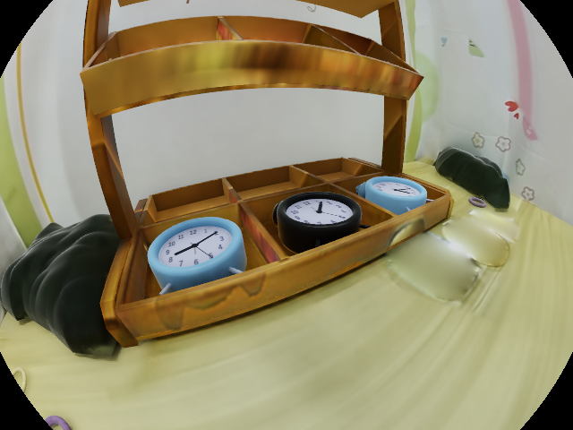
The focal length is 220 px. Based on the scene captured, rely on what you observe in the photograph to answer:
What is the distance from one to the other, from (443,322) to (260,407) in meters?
0.146

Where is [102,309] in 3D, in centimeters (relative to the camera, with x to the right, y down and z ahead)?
(-13.4, 6.9, 10.9)

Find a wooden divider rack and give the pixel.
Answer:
[243,42]

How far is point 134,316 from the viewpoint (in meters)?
0.115

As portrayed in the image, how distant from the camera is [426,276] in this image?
0.577 ft

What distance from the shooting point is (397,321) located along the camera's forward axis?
13.9cm

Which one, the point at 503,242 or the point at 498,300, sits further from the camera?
the point at 503,242

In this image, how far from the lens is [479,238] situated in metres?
0.214

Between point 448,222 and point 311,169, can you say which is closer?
point 448,222

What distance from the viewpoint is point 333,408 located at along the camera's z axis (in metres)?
0.089

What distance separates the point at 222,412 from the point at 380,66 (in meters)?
0.341

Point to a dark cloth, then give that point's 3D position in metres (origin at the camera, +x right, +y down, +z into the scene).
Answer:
[483, 174], at (0.400, -0.083, 0.310)

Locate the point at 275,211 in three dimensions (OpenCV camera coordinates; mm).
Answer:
(-12, -3, 237)

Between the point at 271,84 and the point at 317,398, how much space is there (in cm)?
24.9

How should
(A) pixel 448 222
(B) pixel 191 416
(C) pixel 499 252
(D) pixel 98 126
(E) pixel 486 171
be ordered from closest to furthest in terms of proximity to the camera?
(B) pixel 191 416
(D) pixel 98 126
(C) pixel 499 252
(A) pixel 448 222
(E) pixel 486 171

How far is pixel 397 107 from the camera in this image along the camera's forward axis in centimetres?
29.5

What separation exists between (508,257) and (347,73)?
0.299 meters

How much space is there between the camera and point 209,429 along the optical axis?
7.5cm

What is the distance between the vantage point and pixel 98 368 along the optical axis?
0.093m
